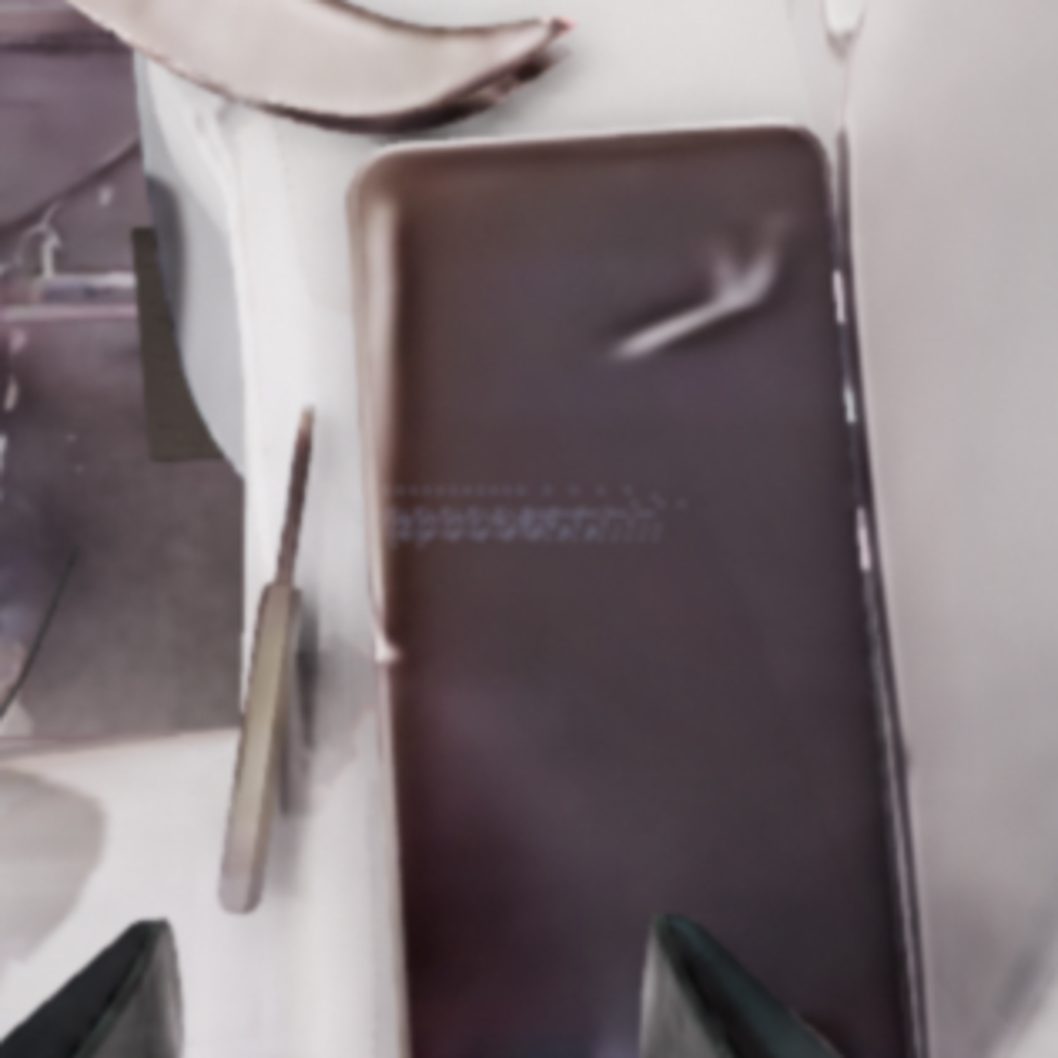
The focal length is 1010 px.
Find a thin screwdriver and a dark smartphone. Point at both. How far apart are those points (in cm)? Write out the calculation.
Thin screwdriver: pixel (262, 721), depth ~ 15.2 cm
Dark smartphone: pixel (627, 386), depth ~ 15.4 cm
Offset across the image ~ 7.5 cm
Depth offset = 15.4 - 15.2 = 0.2 cm
Total distance = sqrt(offset across the image**2 + depth offset**2) = sqrt(7.5**2 + 0.2**2) = 7.5 cm
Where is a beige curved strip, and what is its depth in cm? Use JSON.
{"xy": [232, 8], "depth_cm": 16.2}
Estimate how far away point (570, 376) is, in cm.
15.4
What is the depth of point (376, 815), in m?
0.160
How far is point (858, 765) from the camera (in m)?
0.150
